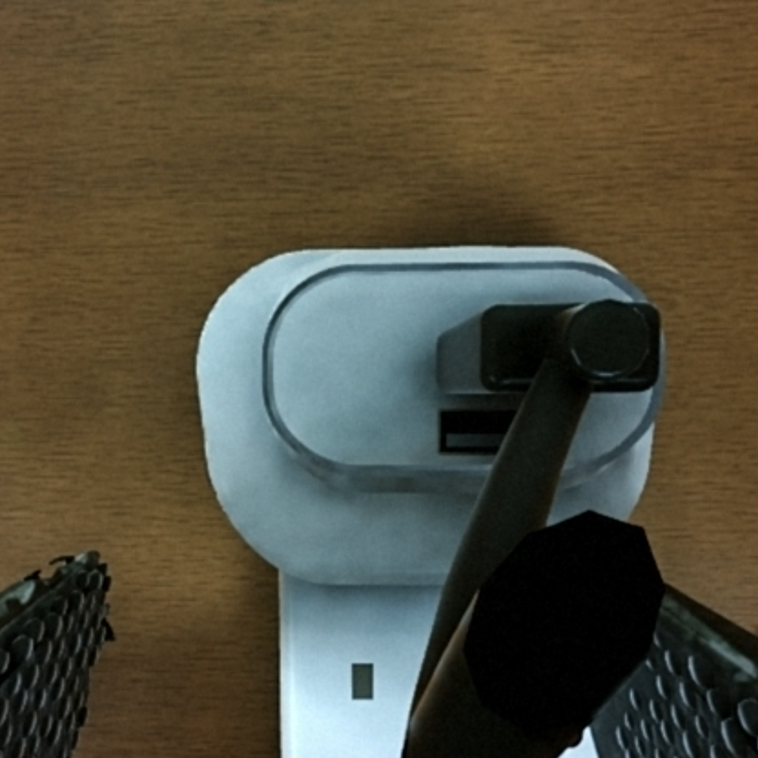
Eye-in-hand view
finger alignment to point (261, 62): 17mm left, 72mm up
point (137, 294) left-right offset relative to the gripper: 43mm left
fingertip approach offset of point (261, 62): 80mm
wrist cam up-down from the tool axis to point (137, 294): 29mm up
L/R of point (237, 567) w.r.t. gripper: Left
